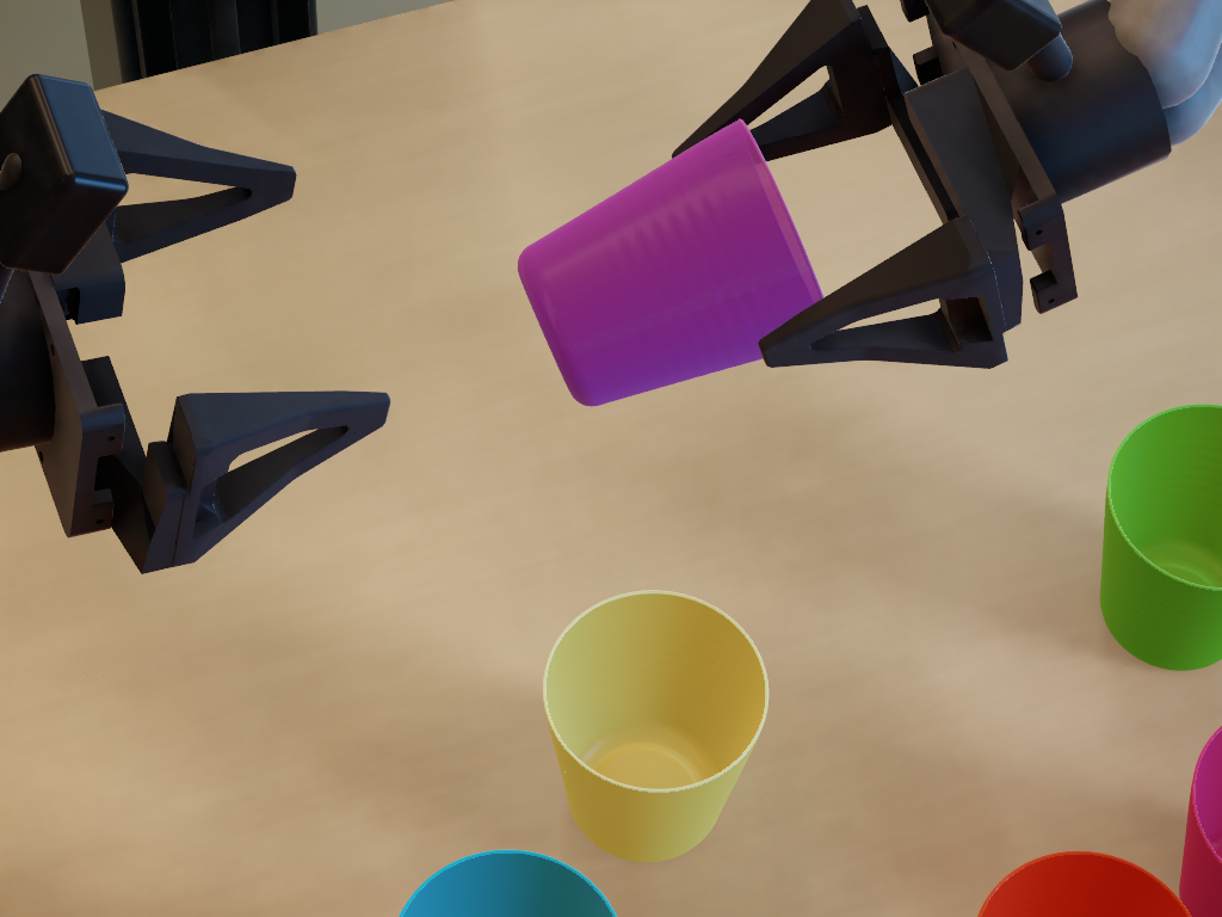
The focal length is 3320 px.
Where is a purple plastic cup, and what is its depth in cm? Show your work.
Position in the image: (642, 297)
Opposite edges: (546, 341), (792, 218)
Apparent span = sqrt((792 - 546)**2 + (341 - 218)**2) = 275 px
True span ~ 8.7 cm
Distance from the camera = focal length * true span / apparent span = 3320 * 8.7 / 275 = 105.0 cm
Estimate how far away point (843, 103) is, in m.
1.100
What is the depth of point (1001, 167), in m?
1.033
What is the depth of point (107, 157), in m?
0.938
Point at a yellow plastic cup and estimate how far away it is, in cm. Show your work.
Position in the image: (639, 793)
Opposite edges: (584, 834), (701, 600)
Apparent span = sqrt((701 - 584)**2 + (834 - 600)**2) = 262 px
True span ~ 9.6 cm
Distance from the camera = focal length * true span / apparent span = 3320 * 9.6 / 262 = 121.6 cm
